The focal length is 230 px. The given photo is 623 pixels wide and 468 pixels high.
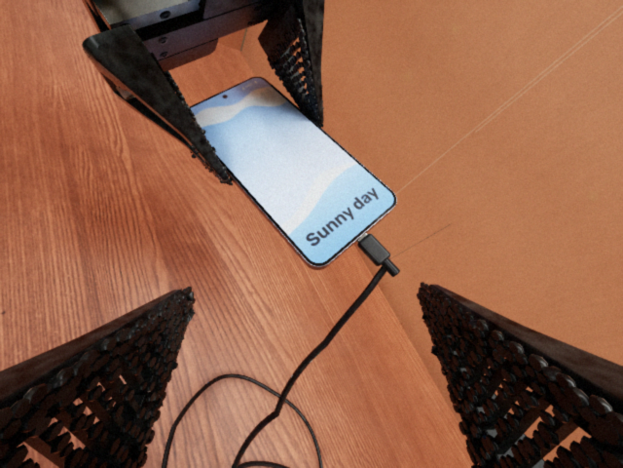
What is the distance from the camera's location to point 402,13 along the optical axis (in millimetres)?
377

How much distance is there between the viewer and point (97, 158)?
34.5 cm

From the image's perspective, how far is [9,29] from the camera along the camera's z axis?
1.243 ft

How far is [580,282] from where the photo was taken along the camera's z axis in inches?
11.18

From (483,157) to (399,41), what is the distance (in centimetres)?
24.1

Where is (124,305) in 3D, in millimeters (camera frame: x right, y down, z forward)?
(-222, 85, 274)

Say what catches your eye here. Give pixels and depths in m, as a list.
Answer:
- black charging cable [356,306]: 0.142 m
- small usb plug [381,255]: 0.138 m
- phone [283,188]: 0.151 m

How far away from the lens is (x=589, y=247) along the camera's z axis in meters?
0.274

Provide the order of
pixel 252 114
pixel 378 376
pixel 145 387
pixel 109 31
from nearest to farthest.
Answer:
pixel 145 387 → pixel 109 31 → pixel 252 114 → pixel 378 376

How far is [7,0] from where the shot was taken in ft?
1.329

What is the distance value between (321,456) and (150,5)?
44.0 centimetres

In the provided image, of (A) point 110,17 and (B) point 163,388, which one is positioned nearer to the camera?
(B) point 163,388

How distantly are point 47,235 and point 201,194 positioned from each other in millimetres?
190

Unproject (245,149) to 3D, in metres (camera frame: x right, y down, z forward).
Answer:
(-0.046, -0.059, 0.162)

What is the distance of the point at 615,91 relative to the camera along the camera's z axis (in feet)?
0.791

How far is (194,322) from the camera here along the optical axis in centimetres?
30.1

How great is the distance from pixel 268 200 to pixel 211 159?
0.040 m

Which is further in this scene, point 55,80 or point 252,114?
point 55,80
